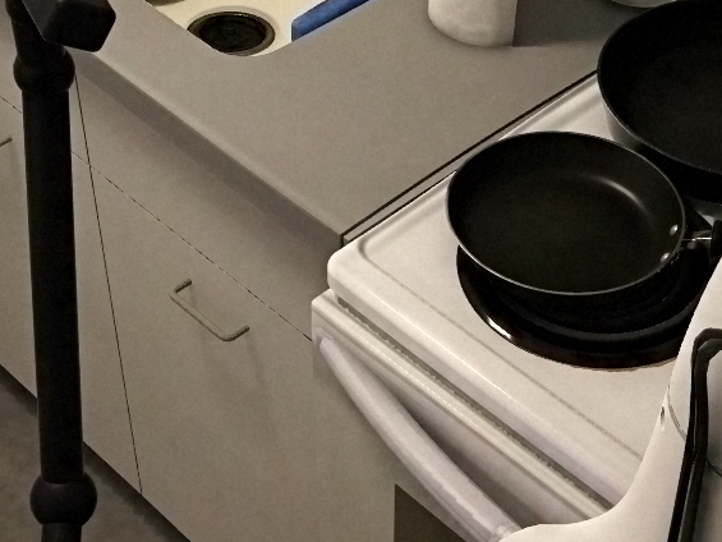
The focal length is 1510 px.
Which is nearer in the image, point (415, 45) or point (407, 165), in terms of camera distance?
point (407, 165)

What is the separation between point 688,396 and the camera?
598 millimetres

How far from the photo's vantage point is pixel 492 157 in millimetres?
1344

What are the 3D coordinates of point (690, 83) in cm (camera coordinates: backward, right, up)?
(-145.4, 32.1, 18.2)

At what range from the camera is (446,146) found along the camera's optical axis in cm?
140.7

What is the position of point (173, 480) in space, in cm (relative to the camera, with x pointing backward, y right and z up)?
(-200.7, -24.8, -27.5)

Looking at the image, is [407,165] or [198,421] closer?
[407,165]

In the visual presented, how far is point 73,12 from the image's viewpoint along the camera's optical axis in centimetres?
85.5

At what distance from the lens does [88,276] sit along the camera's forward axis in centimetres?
186.7

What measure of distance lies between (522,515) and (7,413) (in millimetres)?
1321

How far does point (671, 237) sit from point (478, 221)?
16.7cm

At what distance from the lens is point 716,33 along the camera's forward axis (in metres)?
1.493

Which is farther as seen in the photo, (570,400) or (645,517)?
(570,400)

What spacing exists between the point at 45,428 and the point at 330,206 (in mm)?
391

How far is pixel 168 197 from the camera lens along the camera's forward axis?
159.1cm

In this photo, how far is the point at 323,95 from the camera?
1.461 metres

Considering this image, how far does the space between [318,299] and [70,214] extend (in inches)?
13.94
